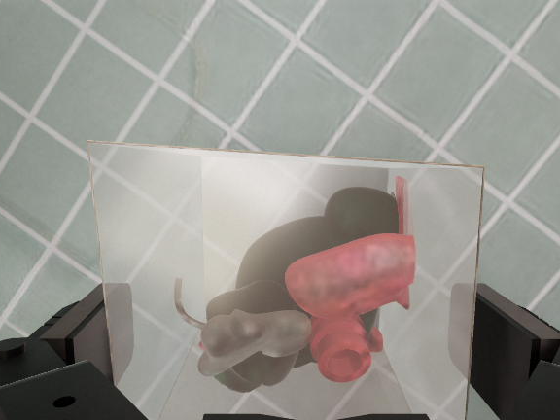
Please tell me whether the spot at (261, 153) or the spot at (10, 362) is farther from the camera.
spot at (261, 153)
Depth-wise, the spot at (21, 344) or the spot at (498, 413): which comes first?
spot at (21, 344)
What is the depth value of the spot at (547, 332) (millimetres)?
90
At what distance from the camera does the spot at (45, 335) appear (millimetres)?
86
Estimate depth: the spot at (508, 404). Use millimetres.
95
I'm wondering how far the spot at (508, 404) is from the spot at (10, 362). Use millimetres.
94
